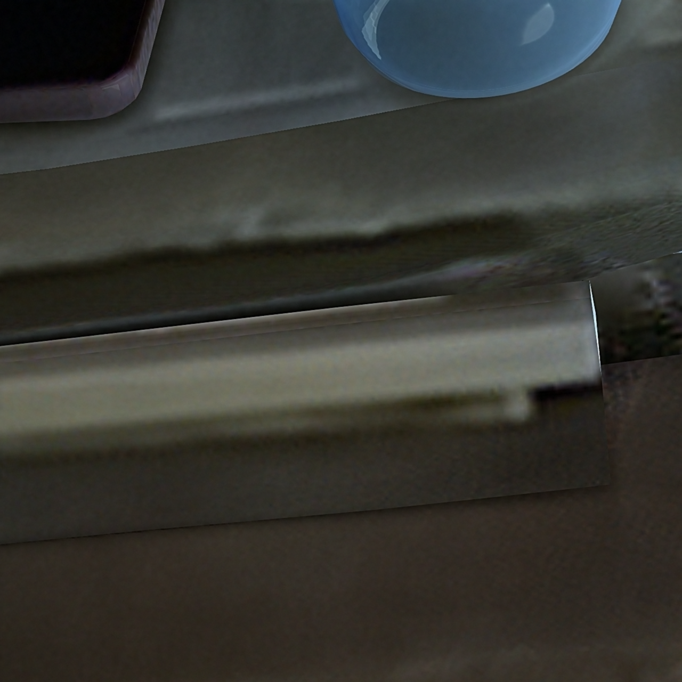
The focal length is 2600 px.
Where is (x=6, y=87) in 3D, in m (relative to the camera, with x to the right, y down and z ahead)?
(-0.072, -0.054, 0.557)

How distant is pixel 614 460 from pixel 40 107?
5.65 inches

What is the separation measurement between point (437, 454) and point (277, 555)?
40mm

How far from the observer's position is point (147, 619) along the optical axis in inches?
20.97

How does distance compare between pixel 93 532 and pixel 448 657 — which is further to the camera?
pixel 93 532

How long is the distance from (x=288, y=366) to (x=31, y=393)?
54mm

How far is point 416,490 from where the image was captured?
0.539 meters

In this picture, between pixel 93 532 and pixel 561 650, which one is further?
pixel 93 532

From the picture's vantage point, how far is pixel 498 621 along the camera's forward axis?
20.43 inches

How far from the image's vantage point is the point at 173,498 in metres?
0.544

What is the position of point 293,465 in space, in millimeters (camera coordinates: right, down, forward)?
(-10, 26, 537)

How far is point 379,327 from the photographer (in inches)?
20.48

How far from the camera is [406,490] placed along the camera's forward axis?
53.9cm

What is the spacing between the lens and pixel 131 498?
54.5 centimetres

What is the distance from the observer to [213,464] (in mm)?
538
